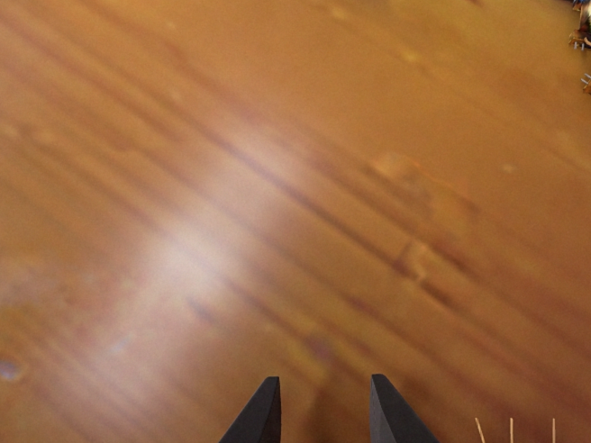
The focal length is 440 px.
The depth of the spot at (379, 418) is 0.086 m.
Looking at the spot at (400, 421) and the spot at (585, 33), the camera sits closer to the spot at (400, 421).
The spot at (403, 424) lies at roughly 0.076 m from the camera.
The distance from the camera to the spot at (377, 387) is 0.092 m.
